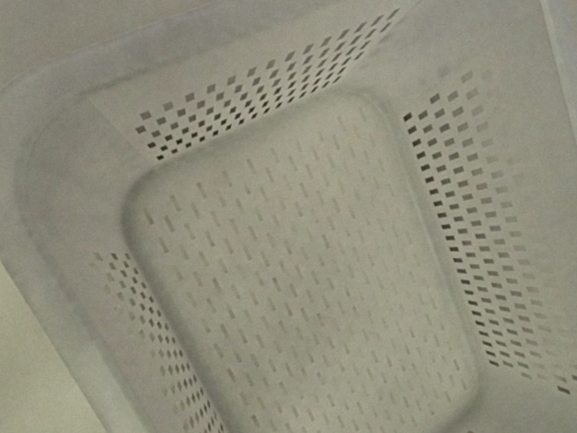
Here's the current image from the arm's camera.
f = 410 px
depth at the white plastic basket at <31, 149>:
12.9 centimetres.
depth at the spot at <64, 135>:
14.4 centimetres.
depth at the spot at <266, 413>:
27.1 centimetres.
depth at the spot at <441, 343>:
32.8 centimetres.
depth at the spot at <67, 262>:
14.1 centimetres.
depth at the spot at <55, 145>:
14.1 centimetres.
